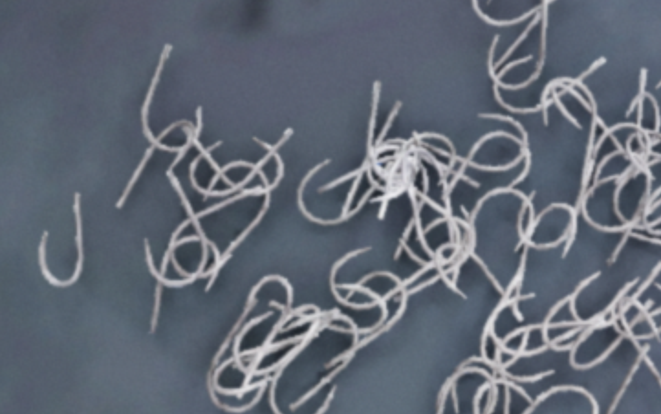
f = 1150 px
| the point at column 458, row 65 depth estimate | 15.6 centimetres. |
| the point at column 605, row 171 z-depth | 15.1 centimetres. |
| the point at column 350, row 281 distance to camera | 14.8 centimetres. |
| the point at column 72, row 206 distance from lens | 15.2 centimetres. |
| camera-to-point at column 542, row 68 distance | 15.5 centimetres. |
